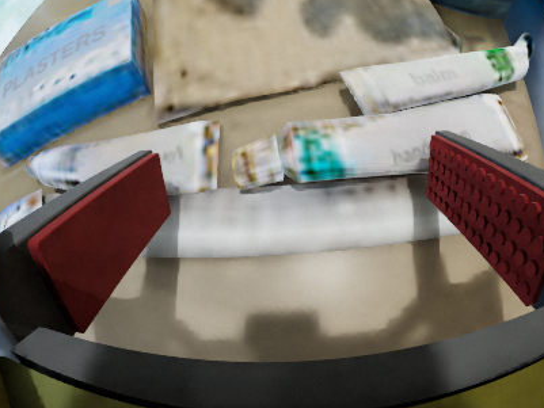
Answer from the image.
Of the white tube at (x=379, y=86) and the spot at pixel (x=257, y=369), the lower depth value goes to the spot at pixel (x=257, y=369).
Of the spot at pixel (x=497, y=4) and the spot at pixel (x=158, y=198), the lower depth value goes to the spot at pixel (x=158, y=198).
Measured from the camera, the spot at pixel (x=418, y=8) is 11.7 centimeters away.
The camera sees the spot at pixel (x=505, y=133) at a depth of 10.2 centimeters.
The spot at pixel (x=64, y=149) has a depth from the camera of 11.3 centimeters.
